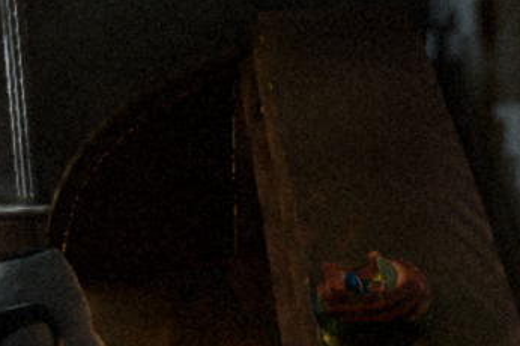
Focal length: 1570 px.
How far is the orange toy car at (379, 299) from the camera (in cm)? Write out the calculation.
True span ≈ 12.4 cm
Edges: (311, 305), (431, 296)
Span in pixels = √((431 − 311)² + (305 − 296)²) = 120 px
Depth = focal length × true span ÷ span in pixels = 1570 × 12.4 ÷ 120 = 162.2 cm
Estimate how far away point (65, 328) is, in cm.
161.6
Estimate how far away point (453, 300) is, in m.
1.68
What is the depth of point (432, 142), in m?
1.92
